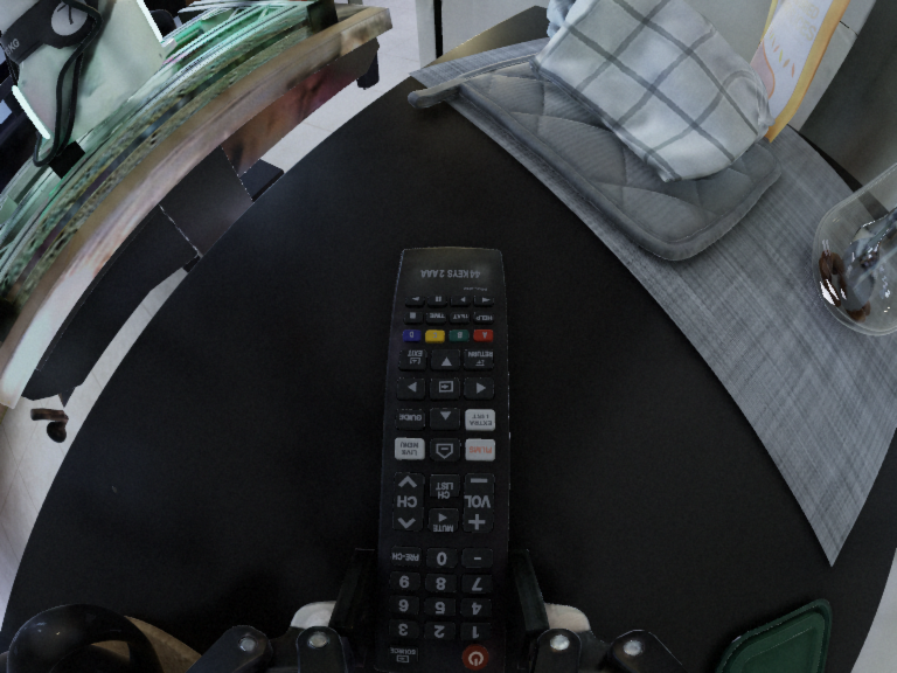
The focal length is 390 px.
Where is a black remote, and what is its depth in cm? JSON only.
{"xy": [438, 430], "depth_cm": 13.0}
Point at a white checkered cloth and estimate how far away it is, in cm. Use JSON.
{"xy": [696, 82], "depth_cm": 17.2}
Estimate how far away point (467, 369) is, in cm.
13.7
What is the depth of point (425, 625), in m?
0.10
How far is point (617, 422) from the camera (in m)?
0.16
